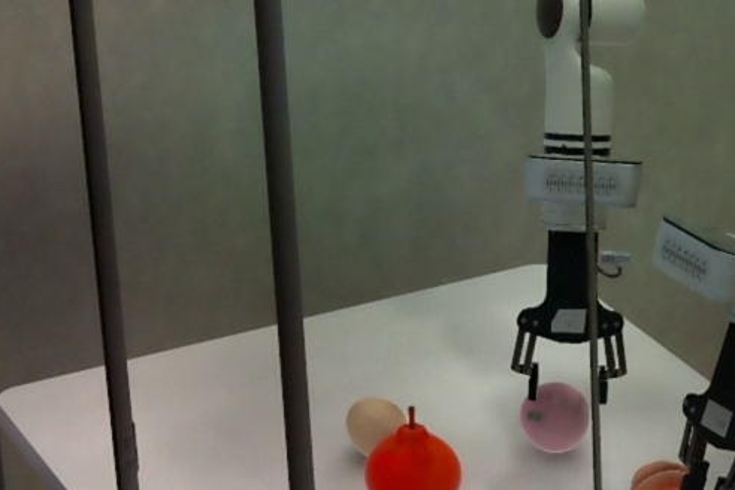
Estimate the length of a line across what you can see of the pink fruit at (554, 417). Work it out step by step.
Actual size ≈ 6.4 cm
Endpoints: (519, 417), (590, 417)
Size in the image = 590 - 519 = 71 px
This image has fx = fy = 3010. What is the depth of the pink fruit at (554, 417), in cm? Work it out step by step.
Distance from the camera = focal length * actual size / size in the image = 3010 * 6.4 / 71 = 271.3 cm
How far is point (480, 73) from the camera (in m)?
3.525
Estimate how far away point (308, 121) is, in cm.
343.7
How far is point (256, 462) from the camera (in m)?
2.727
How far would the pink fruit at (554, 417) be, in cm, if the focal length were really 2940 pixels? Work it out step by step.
Distance from the camera = focal length * actual size / size in the image = 2940 * 6.4 / 71 = 265.0 cm
